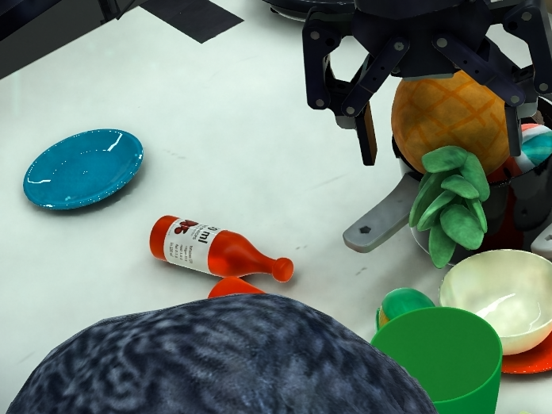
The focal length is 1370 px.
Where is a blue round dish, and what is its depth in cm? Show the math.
Position in the image: (78, 174)
Opposite edges: (23, 188), (143, 149)
Size in pixels = √((143 - 23)² + (188 - 149)²) = 126 px
True size ≈ 9.9 cm
Distance = focal length · true size / size in pixels = 1370 · 9.9 / 126 = 107.6 cm
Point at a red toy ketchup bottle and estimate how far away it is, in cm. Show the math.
Position in the image: (208, 241)
Opposite edges: (215, 275), (227, 230)
Size in pixels = √((227 - 215)² + (275 - 230)²) = 47 px
True size ≈ 3.2 cm
Distance = focal length · true size / size in pixels = 1370 · 3.2 / 47 = 93.3 cm
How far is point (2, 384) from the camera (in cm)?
92.7
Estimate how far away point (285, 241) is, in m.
0.999
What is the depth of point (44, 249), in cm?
103.2
